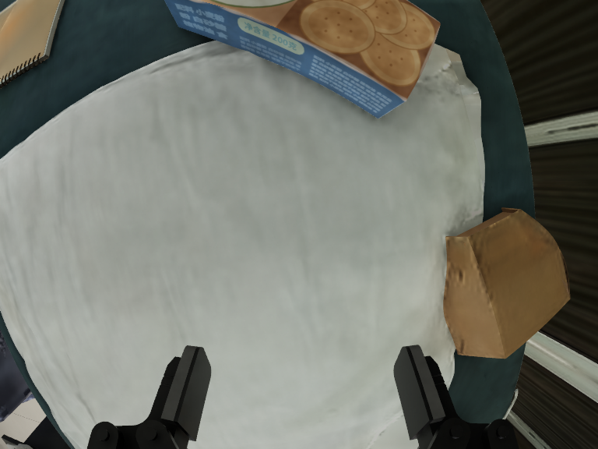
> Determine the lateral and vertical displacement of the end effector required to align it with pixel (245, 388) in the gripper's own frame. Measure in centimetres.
Left by 5.2 centimetres and down by 13.7 centimetres
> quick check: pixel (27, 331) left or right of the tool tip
Left
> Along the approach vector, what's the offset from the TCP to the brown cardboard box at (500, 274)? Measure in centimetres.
7.7 centimetres
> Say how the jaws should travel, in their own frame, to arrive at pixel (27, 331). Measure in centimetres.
Left by 33.0 centimetres, down by 10.1 centimetres and forward by 3.8 centimetres
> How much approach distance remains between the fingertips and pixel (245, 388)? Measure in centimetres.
5.3 centimetres
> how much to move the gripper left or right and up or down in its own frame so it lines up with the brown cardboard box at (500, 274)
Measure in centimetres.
Right by 17.6 centimetres and down by 2.6 centimetres
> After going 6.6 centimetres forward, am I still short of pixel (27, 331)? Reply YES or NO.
NO
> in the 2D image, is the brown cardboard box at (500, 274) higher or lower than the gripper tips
Higher
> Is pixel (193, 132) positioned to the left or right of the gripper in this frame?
Left
